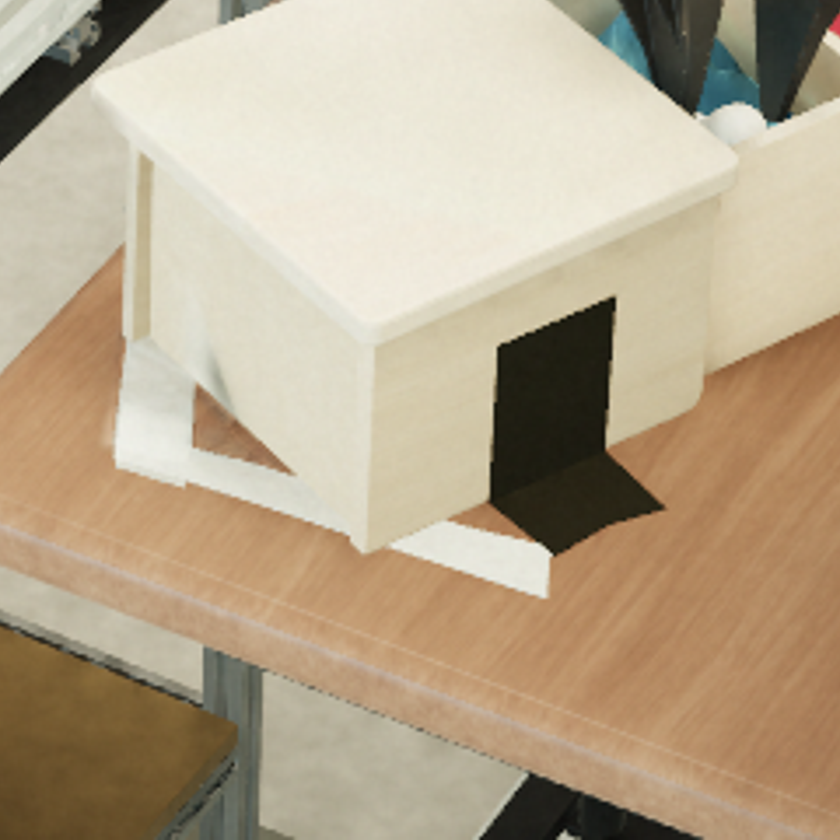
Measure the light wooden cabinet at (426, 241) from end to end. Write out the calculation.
Real span: about 18.7 cm
Endpoints: (200, 35), (637, 433)
Apparent span = sqrt((637 - 200)^2 + (433 - 35)^2) = 591 px
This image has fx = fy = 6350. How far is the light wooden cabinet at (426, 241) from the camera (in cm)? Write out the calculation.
Depth = focal length * real span / apparent span = 6350 * 18.7 / 591 = 200.9 cm
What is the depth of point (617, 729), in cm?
190.2
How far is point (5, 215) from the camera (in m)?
3.168
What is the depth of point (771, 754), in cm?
189.6
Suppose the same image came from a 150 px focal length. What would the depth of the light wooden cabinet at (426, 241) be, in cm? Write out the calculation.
Depth = focal length * real span / apparent span = 150 * 18.7 / 591 = 4.7 cm
